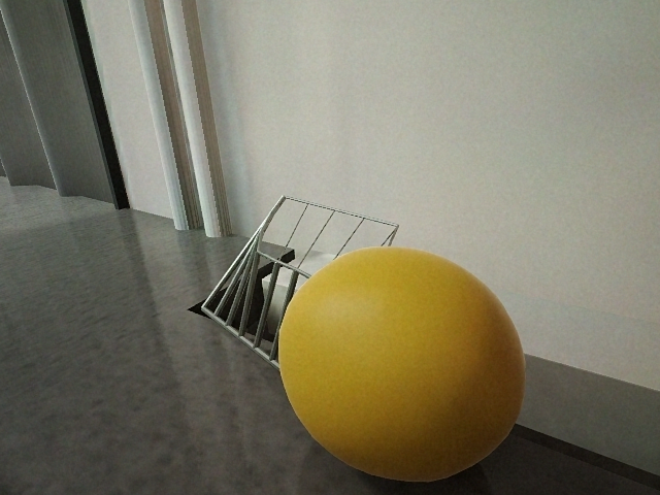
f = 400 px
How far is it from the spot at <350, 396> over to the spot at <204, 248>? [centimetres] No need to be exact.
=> 26 cm
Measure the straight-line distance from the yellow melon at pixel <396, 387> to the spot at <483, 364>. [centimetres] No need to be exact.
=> 2 cm
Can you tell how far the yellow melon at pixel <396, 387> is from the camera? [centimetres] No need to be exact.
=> 10 cm
